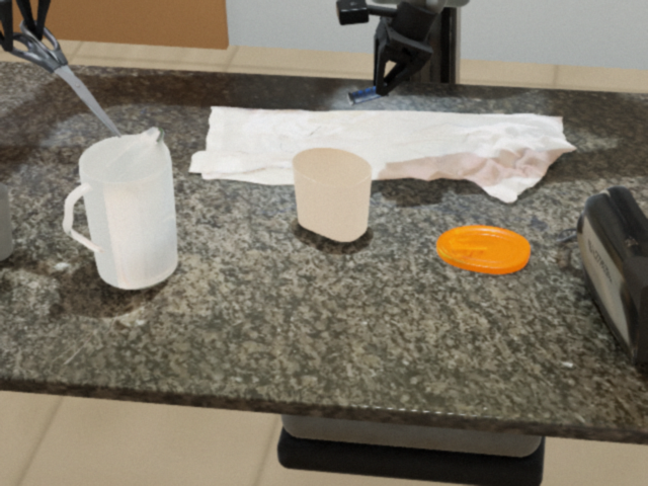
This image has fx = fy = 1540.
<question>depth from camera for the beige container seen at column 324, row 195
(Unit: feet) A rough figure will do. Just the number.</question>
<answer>7</answer>
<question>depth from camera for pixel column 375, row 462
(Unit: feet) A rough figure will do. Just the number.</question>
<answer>9</answer>
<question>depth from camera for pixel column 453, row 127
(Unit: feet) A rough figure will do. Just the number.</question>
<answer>8</answer>
